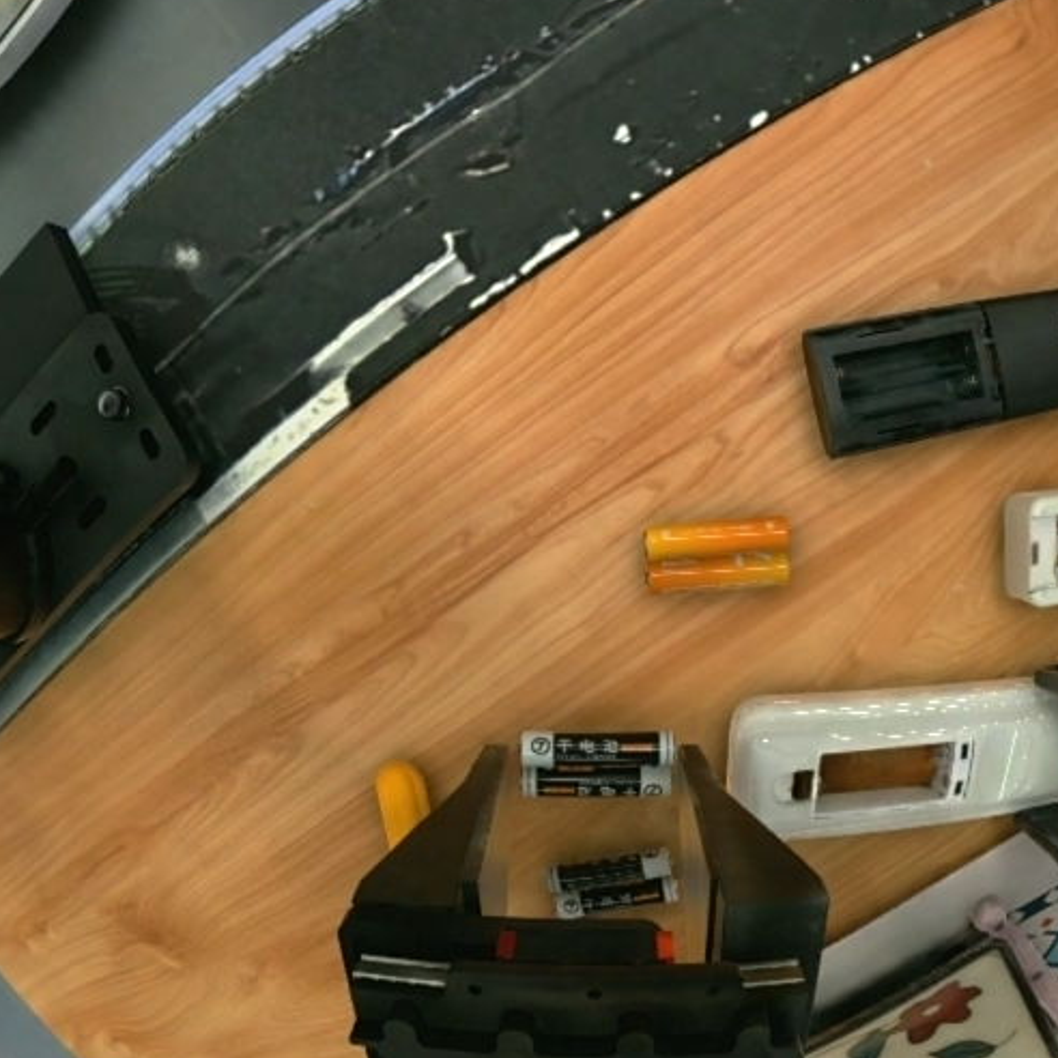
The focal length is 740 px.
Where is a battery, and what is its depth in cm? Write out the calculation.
Position in the image: (598, 785)
Opposite edges: (520, 781), (673, 781)
Apparent span = 673 - 520 = 153 px
True span ≈ 4.3 cm
Depth = focal length * true span / apparent span = 740 * 4.3 / 153 = 20.8 cm
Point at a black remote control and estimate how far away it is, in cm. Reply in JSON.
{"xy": [949, 358], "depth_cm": 21.6}
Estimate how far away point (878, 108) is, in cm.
21.1
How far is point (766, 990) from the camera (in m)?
0.11
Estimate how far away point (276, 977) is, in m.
0.25
